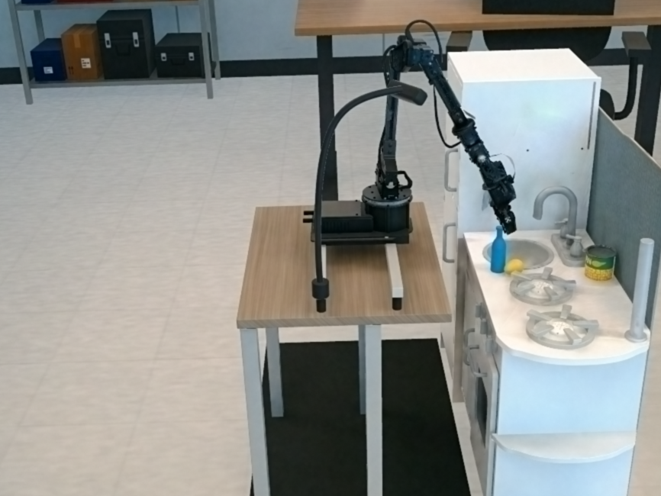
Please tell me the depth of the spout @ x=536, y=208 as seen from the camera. 6.6ft
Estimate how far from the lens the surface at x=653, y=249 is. 5.7ft
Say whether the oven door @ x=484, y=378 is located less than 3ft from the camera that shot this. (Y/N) N
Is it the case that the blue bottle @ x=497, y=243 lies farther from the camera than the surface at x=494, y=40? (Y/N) N
